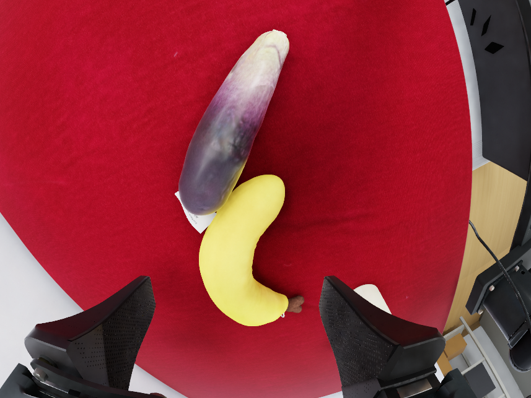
the yellow plush banana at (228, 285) offset from the fingertips along pointing direction: 7.8 cm
gripper lateral delta to the yellow plush banana: 0.9 cm left
end-effector offset to the surface at (171, 13): 5.4 cm left, 18.2 cm up, 8.8 cm forward
end effector proximity winner the eggplant vs the surface at (264, 169): the eggplant
